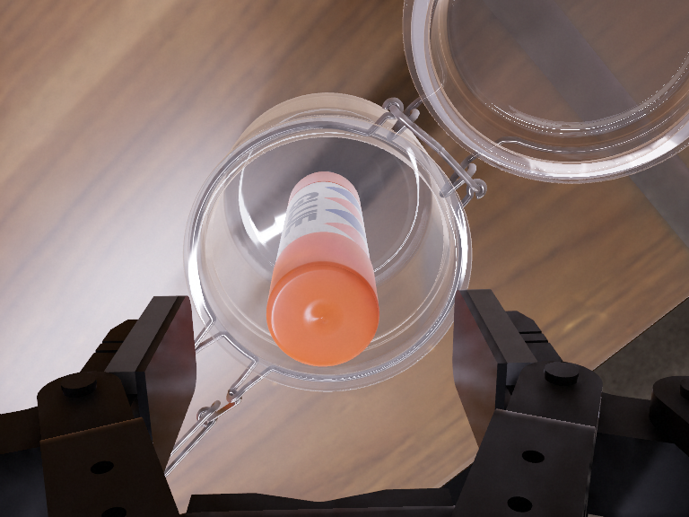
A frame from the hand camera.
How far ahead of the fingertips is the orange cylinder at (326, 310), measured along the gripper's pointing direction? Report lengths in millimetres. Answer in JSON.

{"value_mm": 17}

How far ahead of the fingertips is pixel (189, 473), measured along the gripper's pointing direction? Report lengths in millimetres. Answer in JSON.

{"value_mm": 127}

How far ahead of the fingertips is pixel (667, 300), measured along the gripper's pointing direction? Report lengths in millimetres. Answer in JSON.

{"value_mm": 126}

